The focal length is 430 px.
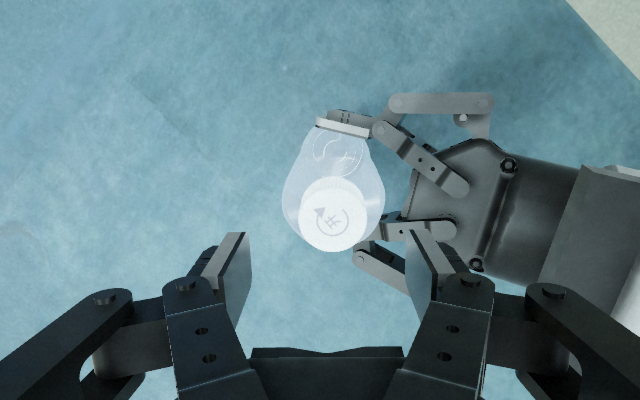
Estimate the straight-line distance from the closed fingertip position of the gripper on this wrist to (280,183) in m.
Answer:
0.23

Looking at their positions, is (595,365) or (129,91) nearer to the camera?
(595,365)

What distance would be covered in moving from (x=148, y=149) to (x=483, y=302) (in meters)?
0.34

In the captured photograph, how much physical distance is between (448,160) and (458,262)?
0.436 ft

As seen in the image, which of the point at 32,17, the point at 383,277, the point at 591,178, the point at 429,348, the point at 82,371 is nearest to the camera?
the point at 429,348

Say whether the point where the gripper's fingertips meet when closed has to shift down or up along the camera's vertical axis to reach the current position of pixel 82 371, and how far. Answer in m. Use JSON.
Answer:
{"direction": "down", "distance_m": 0.156}

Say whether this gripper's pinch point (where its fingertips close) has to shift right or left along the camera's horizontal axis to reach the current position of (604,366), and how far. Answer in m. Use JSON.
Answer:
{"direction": "right", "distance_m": 0.051}

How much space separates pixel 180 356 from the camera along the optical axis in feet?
0.25

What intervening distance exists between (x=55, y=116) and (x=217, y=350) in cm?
36.9

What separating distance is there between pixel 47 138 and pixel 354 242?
0.32 metres

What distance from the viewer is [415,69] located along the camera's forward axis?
0.35 m

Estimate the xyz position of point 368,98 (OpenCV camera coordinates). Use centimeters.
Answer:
(4.0, -8.5, 35.8)

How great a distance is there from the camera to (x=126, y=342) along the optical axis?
0.345 ft

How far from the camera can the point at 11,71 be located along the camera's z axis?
35.6cm

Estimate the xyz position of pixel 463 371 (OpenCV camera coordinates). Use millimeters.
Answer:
(24, 28, 71)

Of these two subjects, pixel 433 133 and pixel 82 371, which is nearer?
pixel 433 133

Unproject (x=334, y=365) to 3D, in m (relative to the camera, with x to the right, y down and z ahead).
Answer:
(0.003, 0.032, 0.082)

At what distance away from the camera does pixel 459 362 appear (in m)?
0.07

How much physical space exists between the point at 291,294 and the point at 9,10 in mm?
335

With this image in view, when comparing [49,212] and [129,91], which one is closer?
[129,91]

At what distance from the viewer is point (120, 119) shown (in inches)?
14.43

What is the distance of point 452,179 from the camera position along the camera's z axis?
24.7 centimetres

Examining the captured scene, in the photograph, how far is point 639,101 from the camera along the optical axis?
354 millimetres

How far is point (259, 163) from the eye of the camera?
0.38 m

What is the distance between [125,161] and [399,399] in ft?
1.21

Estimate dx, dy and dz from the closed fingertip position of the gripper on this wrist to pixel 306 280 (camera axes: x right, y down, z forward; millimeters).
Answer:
(-16, 56, 253)

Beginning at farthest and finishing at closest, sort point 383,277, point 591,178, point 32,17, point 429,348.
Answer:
point 32,17, point 383,277, point 591,178, point 429,348
